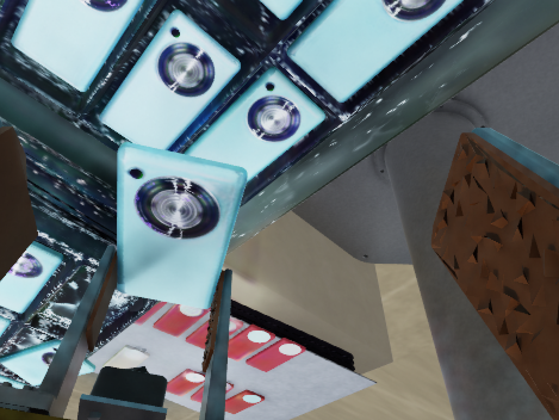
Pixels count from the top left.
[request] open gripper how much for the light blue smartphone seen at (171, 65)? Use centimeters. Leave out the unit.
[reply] 5.5
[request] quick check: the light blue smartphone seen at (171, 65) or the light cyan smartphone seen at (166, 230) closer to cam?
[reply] light cyan smartphone
